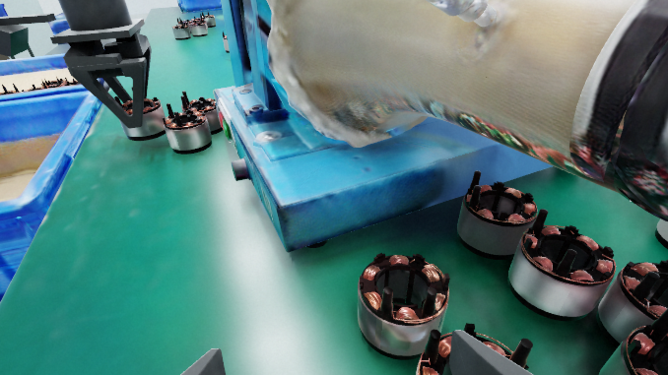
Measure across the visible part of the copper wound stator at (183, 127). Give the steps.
True size ≈ 4.8 cm
Endpoints: (165, 132), (207, 121)
Size in the image = √((207 - 165)² + (132 - 121)²) = 43 px
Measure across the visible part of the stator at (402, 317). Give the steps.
True size ≈ 5.7 cm
Endpoints: (401, 360), (404, 256)
Size in the image = √((404 - 401)² + (360 - 256)²) = 104 px
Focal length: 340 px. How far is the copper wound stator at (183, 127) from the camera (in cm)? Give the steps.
Distance from the camera = focal length · true size / size in the image = 340 · 4.8 / 43 = 38.0 cm
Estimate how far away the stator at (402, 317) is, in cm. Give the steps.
Distance from the camera = focal length · true size / size in the image = 340 · 5.7 / 104 = 18.6 cm
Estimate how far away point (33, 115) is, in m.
0.577
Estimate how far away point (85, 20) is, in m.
0.326
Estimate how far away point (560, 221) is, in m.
0.280
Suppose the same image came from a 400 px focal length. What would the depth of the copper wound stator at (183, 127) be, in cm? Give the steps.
Distance from the camera = focal length · true size / size in the image = 400 · 4.8 / 43 = 44.7 cm
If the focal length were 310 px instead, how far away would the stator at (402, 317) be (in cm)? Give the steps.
Distance from the camera = focal length · true size / size in the image = 310 · 5.7 / 104 = 17.0 cm
